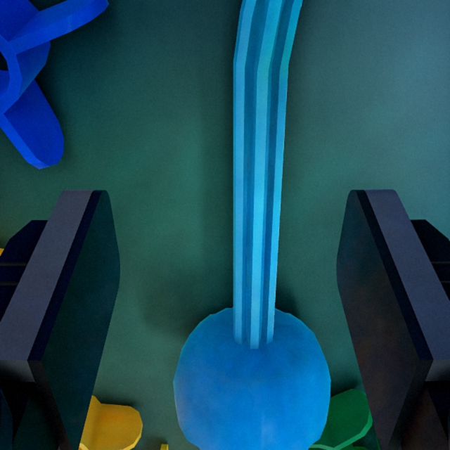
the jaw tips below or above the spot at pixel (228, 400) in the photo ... above
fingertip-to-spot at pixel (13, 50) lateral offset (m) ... left by 0.041
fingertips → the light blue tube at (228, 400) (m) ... 0.060
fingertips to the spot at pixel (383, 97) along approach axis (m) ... 0.048
